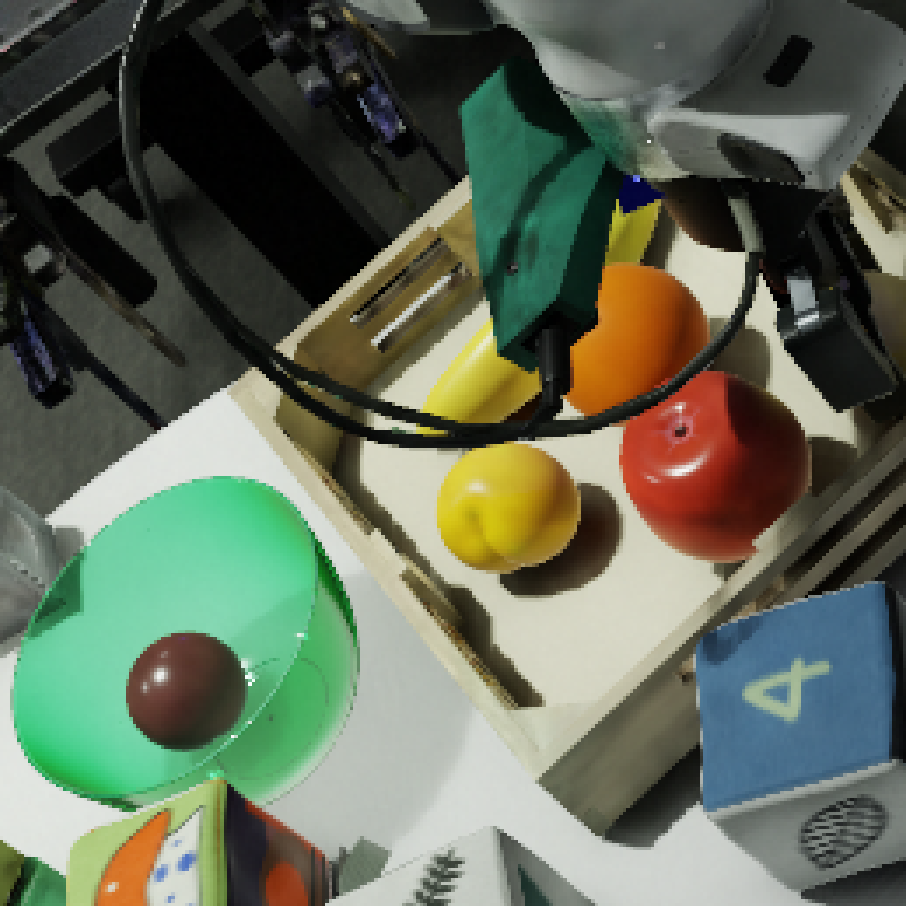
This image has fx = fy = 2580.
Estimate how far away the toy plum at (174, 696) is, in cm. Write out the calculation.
Real size: about 5.1 cm
Opposite edges: (133, 717), (241, 663)
Size in the image = sqrt((241 - 133)^2 + (717 - 663)^2) = 121 px
Depth = focal length * real size / size in the image = 2580 * 5.1 / 121 = 108.7 cm
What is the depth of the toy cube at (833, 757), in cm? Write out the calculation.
Real size: about 10.4 cm
Opposite edges: (787, 602), (866, 867)
Size in the image = sqrt((866 - 787)^2 + (867 - 602)^2) = 277 px
Depth = focal length * real size / size in the image = 2580 * 10.4 / 277 = 96.9 cm
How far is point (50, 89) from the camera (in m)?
1.411
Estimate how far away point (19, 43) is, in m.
1.430
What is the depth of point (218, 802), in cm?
103.1
